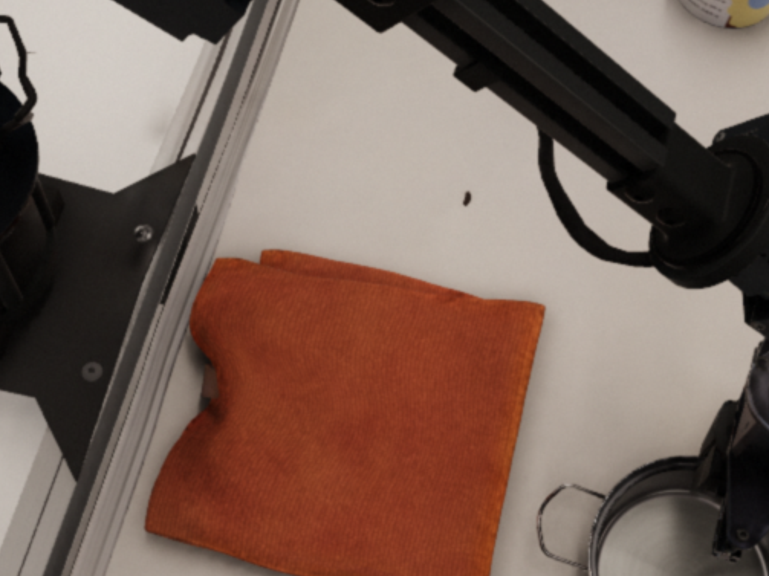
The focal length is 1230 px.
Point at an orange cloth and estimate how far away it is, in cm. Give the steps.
Pixel: (327, 402)
Endpoints: (200, 392), (512, 460)
Size in the image = sqrt((512 - 200)^2 + (460 - 392)^2) = 319 px
Physical size ≈ 14.7 cm
Distance from the camera = focal length * physical size / size in the image = 1230 * 14.7 / 319 = 56.7 cm
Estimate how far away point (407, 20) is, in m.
0.320
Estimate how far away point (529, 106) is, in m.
0.338
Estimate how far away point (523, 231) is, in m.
0.629
